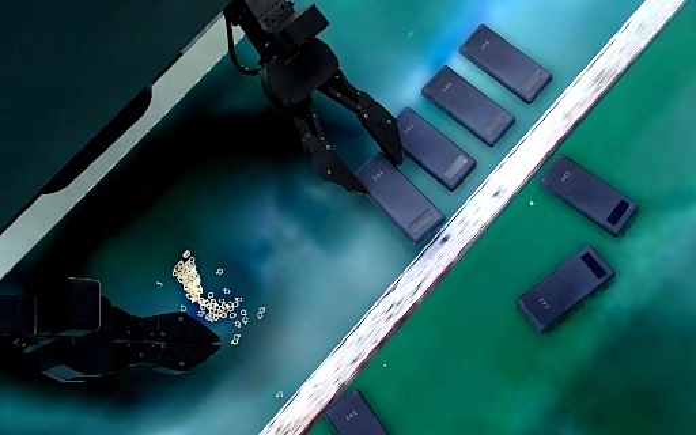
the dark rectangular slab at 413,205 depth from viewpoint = 1.2 m
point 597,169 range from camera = 1.3 m
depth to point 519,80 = 1.3 m
